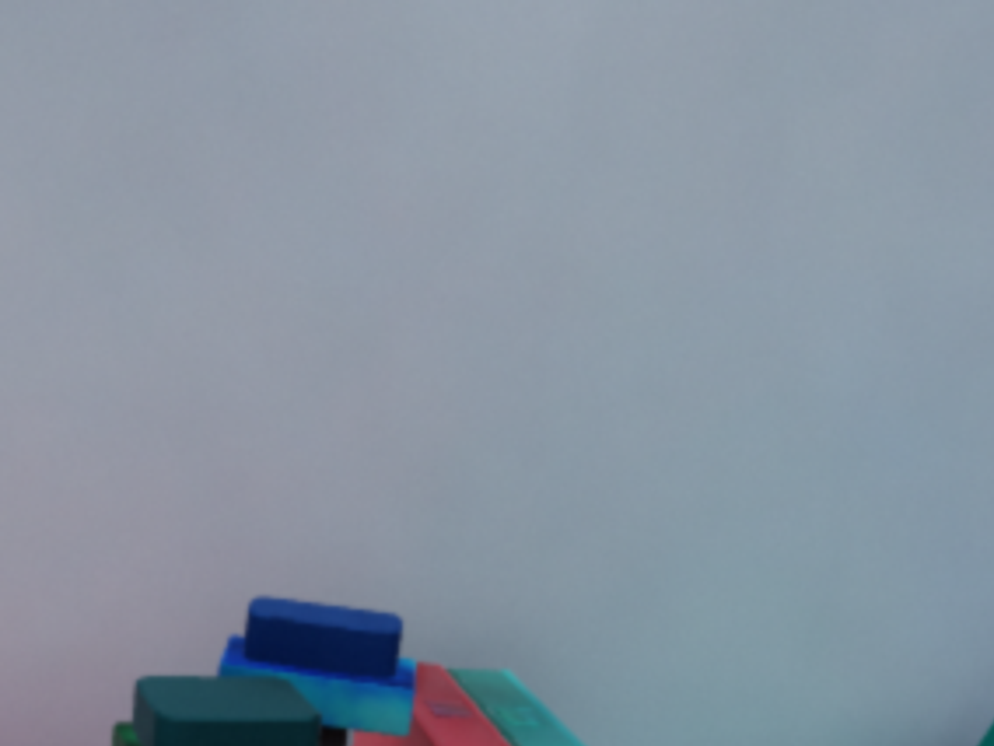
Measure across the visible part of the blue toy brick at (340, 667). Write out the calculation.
True size ≈ 2.8 cm
Endpoints: (224, 650), (416, 678)
Apparent size = √((416 − 224)² + (678 − 650)²) = 194 px
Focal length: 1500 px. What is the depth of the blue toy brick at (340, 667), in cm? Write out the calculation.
Distance = focal length × true size ÷ apparent size = 1500 × 2.8 ÷ 194 = 21.6 cm
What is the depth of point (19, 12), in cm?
25.6
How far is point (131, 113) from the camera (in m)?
0.26
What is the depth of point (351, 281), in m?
0.28
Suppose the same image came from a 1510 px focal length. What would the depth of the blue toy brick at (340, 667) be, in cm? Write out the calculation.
Distance = focal length × true size ÷ apparent size = 1510 × 2.8 ÷ 194 = 21.8 cm
